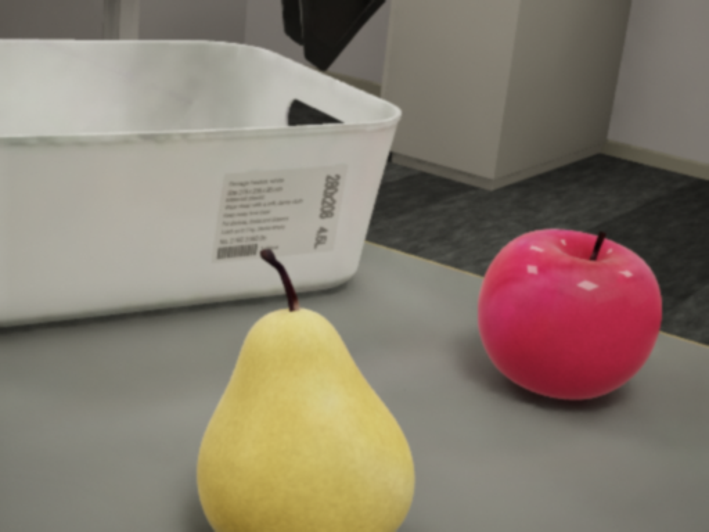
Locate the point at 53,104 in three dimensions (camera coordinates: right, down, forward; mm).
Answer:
(-179, -96, 726)

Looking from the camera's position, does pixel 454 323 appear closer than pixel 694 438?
No

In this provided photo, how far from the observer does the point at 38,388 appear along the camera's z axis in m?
0.51

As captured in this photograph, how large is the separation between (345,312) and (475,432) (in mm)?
133

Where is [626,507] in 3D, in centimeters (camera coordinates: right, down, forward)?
(10.4, 9.3, 46.8)

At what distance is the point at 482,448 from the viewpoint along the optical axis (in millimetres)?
501

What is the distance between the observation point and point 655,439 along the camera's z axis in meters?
0.53

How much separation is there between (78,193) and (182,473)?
5.84 inches

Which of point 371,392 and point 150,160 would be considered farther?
point 150,160

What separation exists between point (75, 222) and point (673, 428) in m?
0.28

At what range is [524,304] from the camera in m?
0.53

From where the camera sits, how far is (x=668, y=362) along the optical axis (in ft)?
1.99

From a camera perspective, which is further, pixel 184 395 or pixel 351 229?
pixel 351 229

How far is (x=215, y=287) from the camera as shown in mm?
602

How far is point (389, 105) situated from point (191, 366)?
0.19 m

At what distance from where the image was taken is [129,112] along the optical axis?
2.466ft

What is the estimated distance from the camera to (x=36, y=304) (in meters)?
0.55

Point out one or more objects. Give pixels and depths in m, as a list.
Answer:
- red apple (537, 298): 0.522 m
- yellow pear (321, 441): 0.377 m
